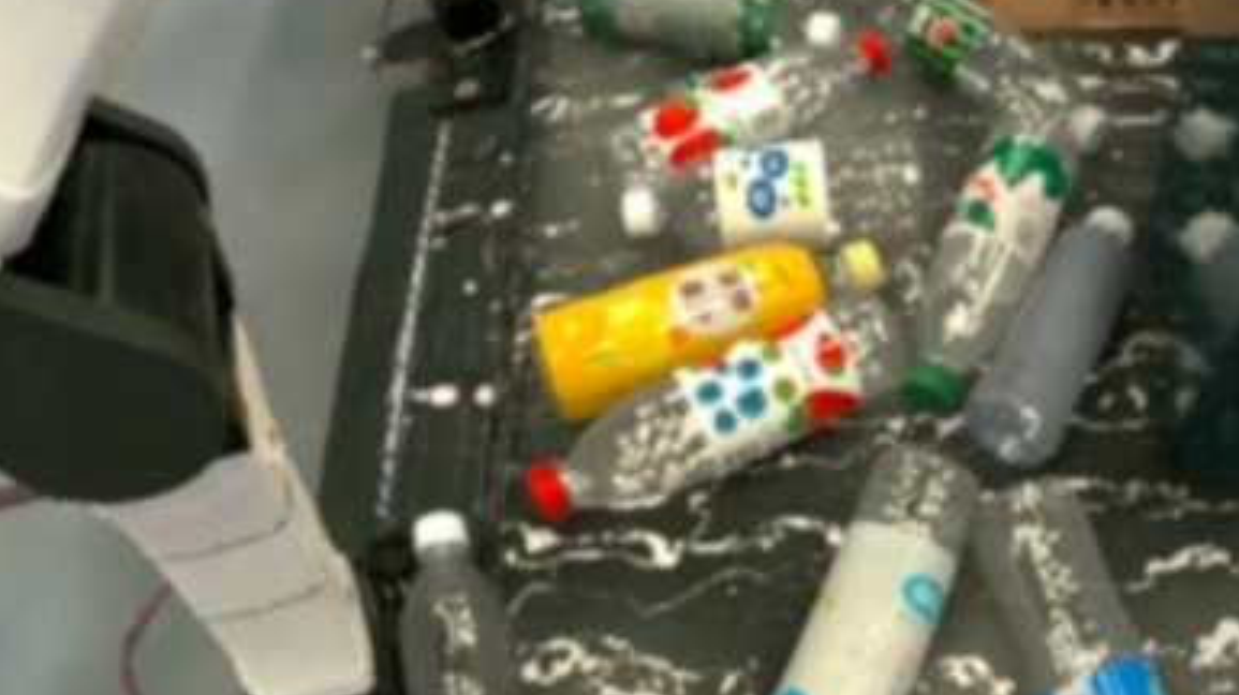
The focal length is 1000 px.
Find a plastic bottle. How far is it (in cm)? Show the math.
Location: (635, 448)
Opposite edges: (556, 489), (897, 327)
Size in pixels = sqrt((897 - 556)^2 + (489 - 327)^2) = 378 px
Real size: about 21.4 cm
Distance from the camera = focal length * real size / size in pixels = 1000 * 21.4 / 378 = 56.6 cm
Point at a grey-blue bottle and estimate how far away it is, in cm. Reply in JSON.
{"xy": [1008, 390], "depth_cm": 51.9}
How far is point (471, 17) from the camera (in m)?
0.824
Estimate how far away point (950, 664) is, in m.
0.502
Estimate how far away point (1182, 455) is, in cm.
50.8
